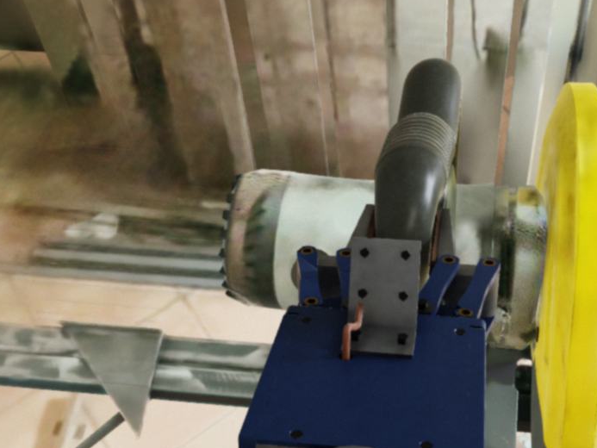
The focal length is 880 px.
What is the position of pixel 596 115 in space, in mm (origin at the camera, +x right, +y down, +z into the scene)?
(187, -68, 536)

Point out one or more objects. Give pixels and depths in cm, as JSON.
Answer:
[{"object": "grey triangular metal plate", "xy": [127, 354], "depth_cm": 97.5}]

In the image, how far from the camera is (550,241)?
1.829ft

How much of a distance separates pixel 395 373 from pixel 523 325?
0.300 metres

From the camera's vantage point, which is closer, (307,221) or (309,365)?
(309,365)

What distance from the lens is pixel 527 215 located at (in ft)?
1.947

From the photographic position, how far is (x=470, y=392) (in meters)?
0.307

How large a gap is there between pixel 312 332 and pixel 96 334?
69.0 cm

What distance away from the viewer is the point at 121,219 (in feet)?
7.300

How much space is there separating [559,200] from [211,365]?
1.739 feet

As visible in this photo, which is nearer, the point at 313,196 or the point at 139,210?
the point at 313,196

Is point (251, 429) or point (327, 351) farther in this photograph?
point (327, 351)

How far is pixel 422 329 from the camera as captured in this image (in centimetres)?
34.2

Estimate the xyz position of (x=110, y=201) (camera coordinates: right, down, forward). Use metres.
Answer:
(-0.466, -0.057, 2.225)

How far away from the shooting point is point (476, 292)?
0.372 meters

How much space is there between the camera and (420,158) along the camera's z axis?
43.0cm

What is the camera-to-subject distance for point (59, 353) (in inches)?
39.00

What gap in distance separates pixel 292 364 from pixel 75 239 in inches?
75.62
